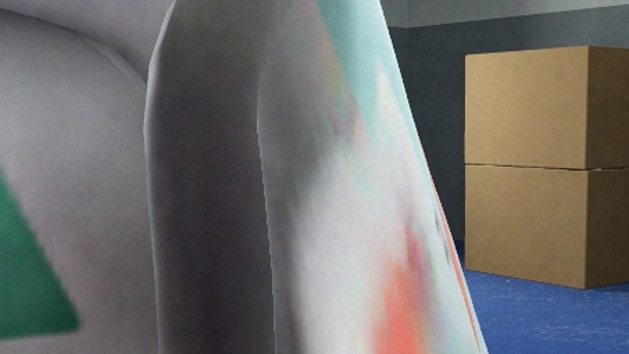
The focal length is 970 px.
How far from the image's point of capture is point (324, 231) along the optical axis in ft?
0.285

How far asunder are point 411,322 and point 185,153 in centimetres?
4.6

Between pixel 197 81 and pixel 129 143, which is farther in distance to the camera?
pixel 129 143

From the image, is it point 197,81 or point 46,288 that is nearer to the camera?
point 197,81

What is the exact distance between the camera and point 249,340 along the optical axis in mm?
68

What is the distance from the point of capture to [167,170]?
0.070 m

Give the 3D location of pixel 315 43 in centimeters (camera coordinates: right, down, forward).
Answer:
(0.0, -1.2, 9.2)

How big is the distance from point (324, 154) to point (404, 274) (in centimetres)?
2.3

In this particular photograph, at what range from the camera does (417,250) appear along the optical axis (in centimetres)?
11.3

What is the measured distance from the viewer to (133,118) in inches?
6.55

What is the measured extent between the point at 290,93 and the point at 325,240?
13 millimetres

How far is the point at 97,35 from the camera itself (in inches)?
6.63

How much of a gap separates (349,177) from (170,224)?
0.099 feet

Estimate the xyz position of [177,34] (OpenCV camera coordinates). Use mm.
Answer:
(-10, -11, 74)

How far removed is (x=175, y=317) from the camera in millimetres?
68

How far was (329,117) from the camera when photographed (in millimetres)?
93

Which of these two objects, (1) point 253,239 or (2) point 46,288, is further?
(2) point 46,288

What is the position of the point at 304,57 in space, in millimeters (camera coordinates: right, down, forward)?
(-1, -11, 89)

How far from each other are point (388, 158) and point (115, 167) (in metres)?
0.067

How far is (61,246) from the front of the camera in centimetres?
15.1

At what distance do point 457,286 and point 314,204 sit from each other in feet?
0.163
